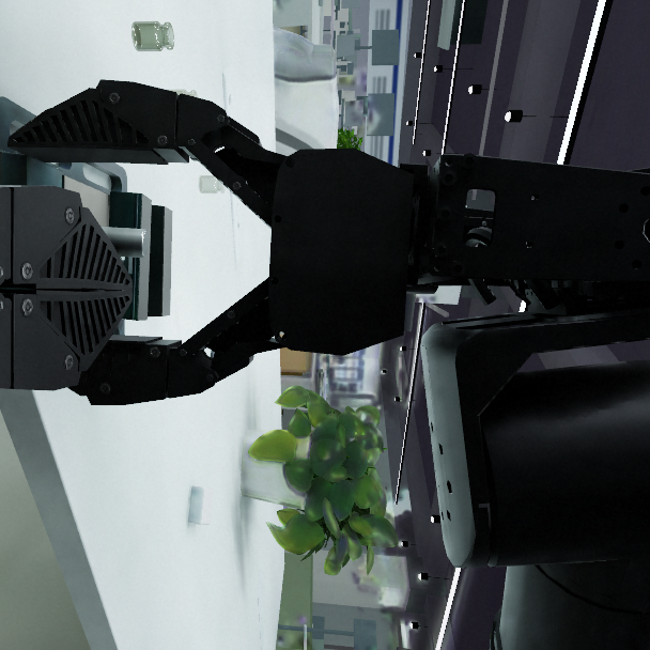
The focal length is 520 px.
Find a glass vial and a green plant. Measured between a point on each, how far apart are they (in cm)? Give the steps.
Glass vial: pixel (149, 30), depth ~ 40.6 cm
Green plant: pixel (330, 475), depth ~ 95.9 cm
Gap in the image plane ~ 55.2 cm
Depth gap = 95.9 - 40.6 = 55.3 cm
Total distance = sqrt(gap in the image plane**2 + depth gap**2) = sqrt(55.2**2 + 55.3**2) = 78.1 cm
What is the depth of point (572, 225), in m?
0.173
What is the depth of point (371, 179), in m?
0.201
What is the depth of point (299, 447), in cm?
101.4
